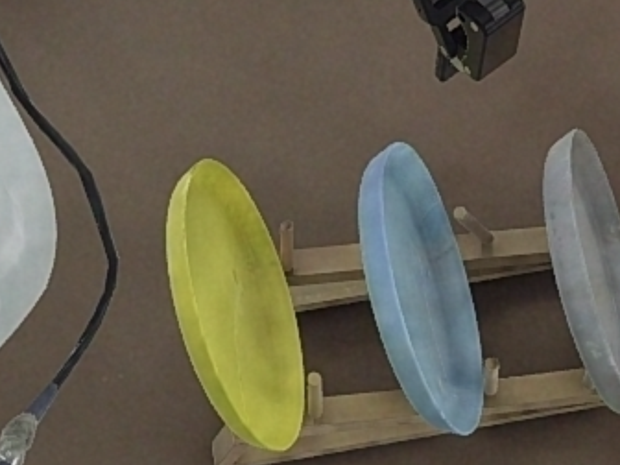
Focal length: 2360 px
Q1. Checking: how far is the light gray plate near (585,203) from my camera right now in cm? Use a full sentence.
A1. In camera coordinates, the light gray plate near (585,203) has a depth of 155 cm.

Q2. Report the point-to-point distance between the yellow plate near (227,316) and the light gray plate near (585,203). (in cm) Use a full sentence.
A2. The real-world distance between the yellow plate near (227,316) and the light gray plate near (585,203) is approximately 26 cm.

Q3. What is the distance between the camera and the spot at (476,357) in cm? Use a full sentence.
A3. The camera sees the spot at (476,357) at a depth of 152 cm.

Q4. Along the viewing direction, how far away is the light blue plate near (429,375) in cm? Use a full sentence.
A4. From the lens, the light blue plate near (429,375) is about 145 cm away.

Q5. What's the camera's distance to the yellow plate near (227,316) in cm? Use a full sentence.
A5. From where the picture was taken, the yellow plate near (227,316) is about 143 cm away.

